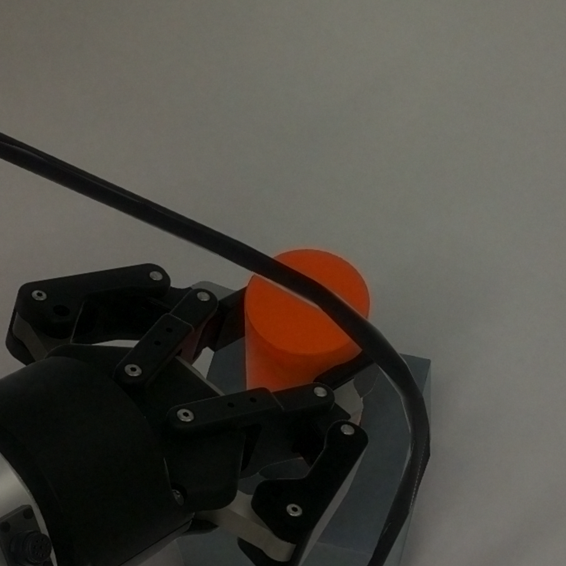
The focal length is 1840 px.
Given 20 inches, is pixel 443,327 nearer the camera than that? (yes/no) No.
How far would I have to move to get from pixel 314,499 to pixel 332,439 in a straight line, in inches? 1.2
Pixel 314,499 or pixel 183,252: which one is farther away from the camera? pixel 183,252
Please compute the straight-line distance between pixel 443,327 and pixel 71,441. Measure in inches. 13.1
